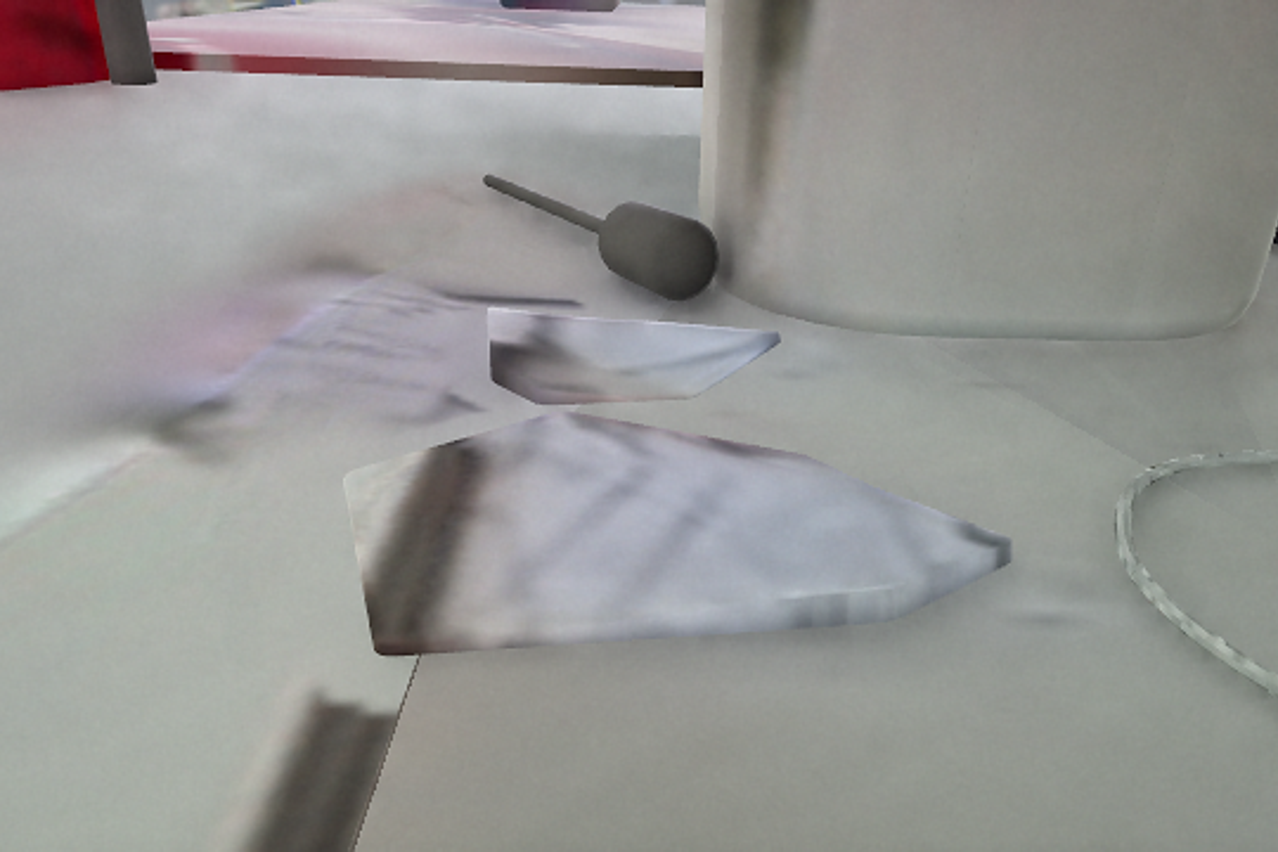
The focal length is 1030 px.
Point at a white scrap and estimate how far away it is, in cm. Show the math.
Location: (749, 538)
Opposite edges: (355, 542), (919, 504)
Size in pixels = sqrt((919 - 355)**2 + (542 - 504)**2) = 565 px
Physical size ~ 5.9 cm
Distance from the camera = focal length * physical size / size in pixels = 1030 * 5.9 / 565 = 10.8 cm
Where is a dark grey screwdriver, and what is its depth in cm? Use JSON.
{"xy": [637, 247], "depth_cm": 17.5}
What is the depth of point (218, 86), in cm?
44.0
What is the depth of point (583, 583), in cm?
9.6
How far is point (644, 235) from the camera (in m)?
0.175
